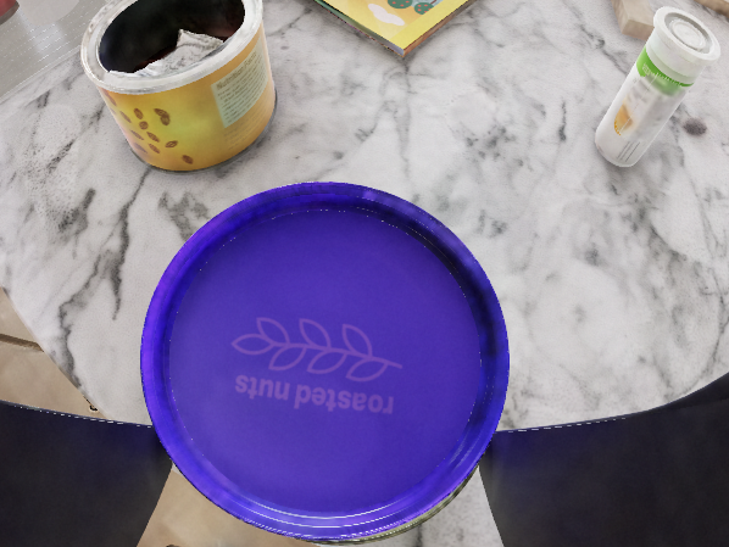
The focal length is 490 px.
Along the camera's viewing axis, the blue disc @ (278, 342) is 111 millimetres out.
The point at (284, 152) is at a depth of 230 millimetres.
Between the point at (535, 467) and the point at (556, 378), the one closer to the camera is the point at (535, 467).
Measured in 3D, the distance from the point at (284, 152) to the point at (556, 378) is 162 millimetres.
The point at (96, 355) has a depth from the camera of 190 millimetres.
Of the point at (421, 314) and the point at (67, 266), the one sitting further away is the point at (67, 266).
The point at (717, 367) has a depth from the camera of 195 millimetres.
